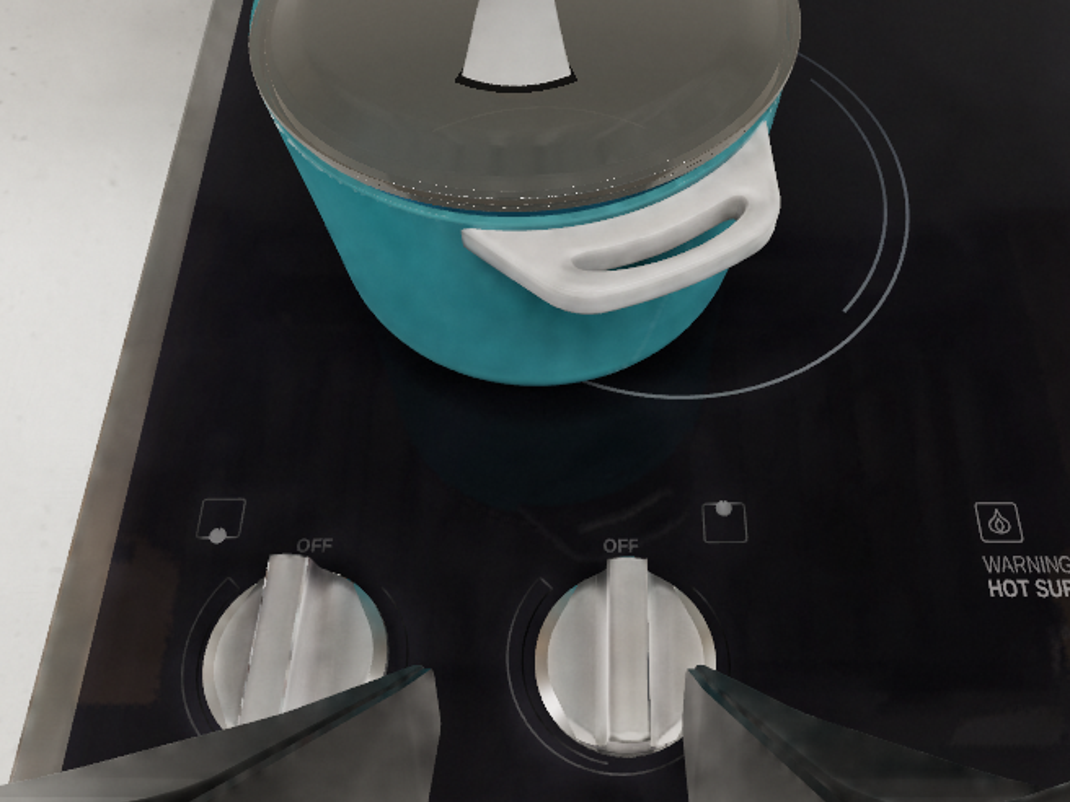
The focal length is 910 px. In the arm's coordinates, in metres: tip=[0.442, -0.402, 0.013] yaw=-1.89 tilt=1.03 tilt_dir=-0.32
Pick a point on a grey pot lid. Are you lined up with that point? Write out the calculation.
Grey pot lid: pixel (687, 17)
Spot straight below the gripper: (571, 757)
Gap right in the image ≈ 0.021 m
Gap up in the image ≈ 0.127 m
Image right, in the arm's axes = (cos(yaw), sin(yaw)) = (cos(-1.89), sin(-1.89)) = (-0.314, -0.949)
Image up, in the arm's axes = (-sin(yaw), cos(yaw)) = (0.949, -0.314)
Move = gap right × image right + gap up × image up = 0.021 × (-0.314, -0.949) + 0.127 × (0.949, -0.314) = (0.114, -0.060) m
New position = tip + move = (0.442, -0.402) + (0.114, -0.060) = (0.556, -0.462) m
Length of the move = √(0.114² + (-0.060)²) = 0.129 m
Lined up (within 0.02 m)? 0.129 ≥ 0.02, so no
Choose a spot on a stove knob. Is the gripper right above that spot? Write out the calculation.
Stove knob: pixel (625, 613)
Spot straight below the gripper: (571, 757)
Gap right in the image ≈ 0.011 m
Gap up in the image ≈ 0.028 m
Image right, in the arm's axes = (cos(yaw), sin(yaw)) = (cos(-1.89), sin(-1.89)) = (-0.314, -0.949)
Image up, in the arm's axes = (-sin(yaw), cos(yaw)) = (0.949, -0.314)
Move = gap right × image right + gap up × image up = 0.011 × (-0.314, -0.949) + 0.028 × (0.949, -0.314) = (0.023, -0.019) m
New position = tip + move = (0.442, -0.402) + (0.023, -0.019) = (0.465, -0.421) m
Length of the move = √(0.023² + (-0.019)²) = 0.030 m
Lined up (within 0.02 m)? 0.030 ≥ 0.02, so no
